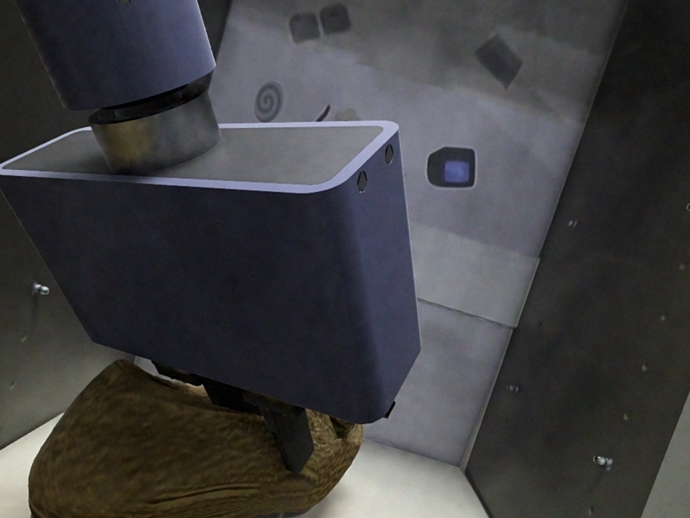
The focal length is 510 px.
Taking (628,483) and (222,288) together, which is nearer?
(222,288)

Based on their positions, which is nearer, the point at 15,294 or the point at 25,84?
the point at 25,84

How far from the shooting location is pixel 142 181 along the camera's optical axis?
0.14 meters

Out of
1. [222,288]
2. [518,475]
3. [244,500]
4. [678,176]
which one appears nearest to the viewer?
[222,288]

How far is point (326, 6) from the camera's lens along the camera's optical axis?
1.699 feet

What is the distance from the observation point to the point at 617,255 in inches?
15.00

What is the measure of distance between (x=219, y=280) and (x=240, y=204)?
3.2 cm

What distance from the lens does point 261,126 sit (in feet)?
0.56

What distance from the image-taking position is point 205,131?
0.512ft

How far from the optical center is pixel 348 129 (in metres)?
0.15

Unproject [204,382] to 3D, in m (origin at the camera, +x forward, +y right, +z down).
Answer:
(0.219, -0.062, 0.055)

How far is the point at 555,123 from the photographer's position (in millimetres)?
522

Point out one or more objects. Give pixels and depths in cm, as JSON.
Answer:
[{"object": "brown shoe", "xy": [111, 455], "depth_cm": 18.5}]

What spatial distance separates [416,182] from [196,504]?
38.4 cm

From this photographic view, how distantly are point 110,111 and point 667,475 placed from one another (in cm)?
27.4

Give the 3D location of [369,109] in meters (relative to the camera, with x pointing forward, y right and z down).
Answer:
(0.519, 0.023, -0.147)

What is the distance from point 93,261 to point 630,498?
0.30 metres

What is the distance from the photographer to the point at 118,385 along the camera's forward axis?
20.0 centimetres
